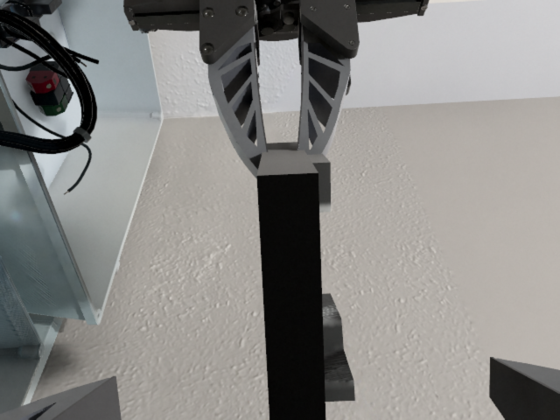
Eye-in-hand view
- Looking at the image, how far left or right of the fingertips is the spot at (68, 314)? No need to be exact. Tell me briefly.
- Looks like 7 inches to the left.
- fingertips to the spot at (76, 243), forward component along the tool axis only? No need to be exact. Tell me briefly.
- About 15 inches, forward only.
- To grab the spot at (76, 243), do I steer left or right? Tell me briefly.
- My answer: left.
- Determine whether the spot at (285, 285) is within 3.8 inches of the end-effector fingertips.
- Yes
